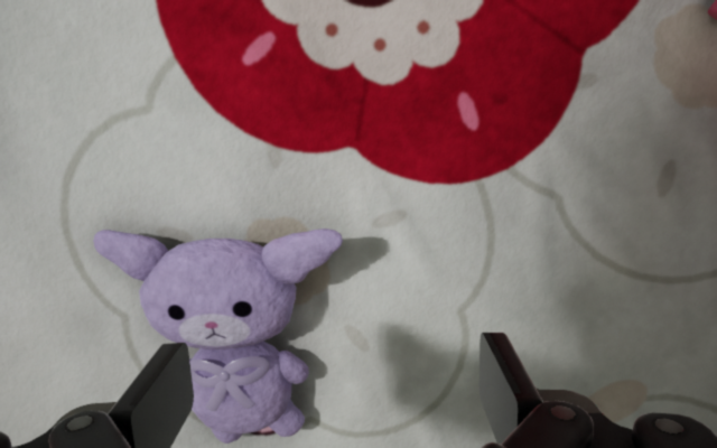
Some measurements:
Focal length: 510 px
Estimate the true distance between the spot at pixel x=658, y=431 and the spot at pixel x=62, y=446.
Answer: 0.116 metres.
What is the distance between the camera and the spot at pixel x=658, y=431?
Answer: 0.098 metres.
Say whether the purple plush toy at x=233, y=313 is located less than 0.4 metres from the camera that shot this.
Answer: Yes.
Figure out whether the spot at pixel x=185, y=260 or the spot at pixel x=62, y=446 is nearer the camera.
Answer: The spot at pixel x=62, y=446.
Would you say the spot at pixel x=103, y=418 sits under 0.058 metres away from the camera?
Answer: No.
If I'm looking through this camera, how far away is the spot at pixel x=673, y=440?
Answer: 0.095 metres.
